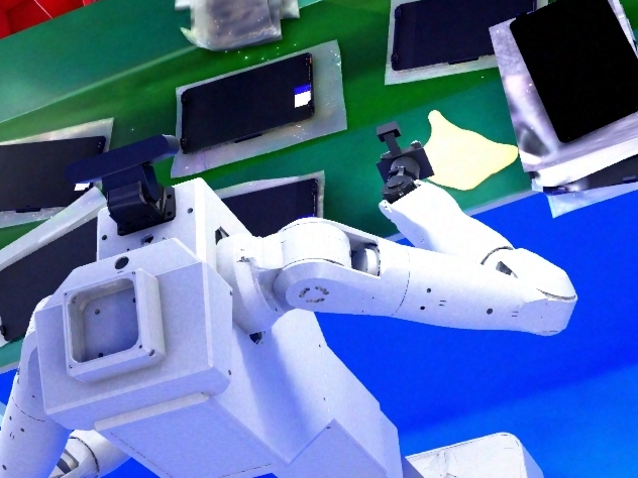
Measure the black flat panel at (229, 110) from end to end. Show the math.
Actual size ≈ 33.7 cm
Endpoints: (181, 125), (312, 85)
Size in the image = √((312 - 181)² + (125 - 85)²) = 137 px
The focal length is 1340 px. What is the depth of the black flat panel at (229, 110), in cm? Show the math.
Depth = focal length · actual size / size in the image = 1340 · 33.7 / 137 = 329.6 cm
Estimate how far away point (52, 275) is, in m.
3.080
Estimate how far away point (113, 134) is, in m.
3.277
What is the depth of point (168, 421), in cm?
189.7
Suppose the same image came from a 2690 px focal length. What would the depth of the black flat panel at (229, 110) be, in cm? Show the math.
Depth = focal length · actual size / size in the image = 2690 · 33.7 / 137 = 661.7 cm
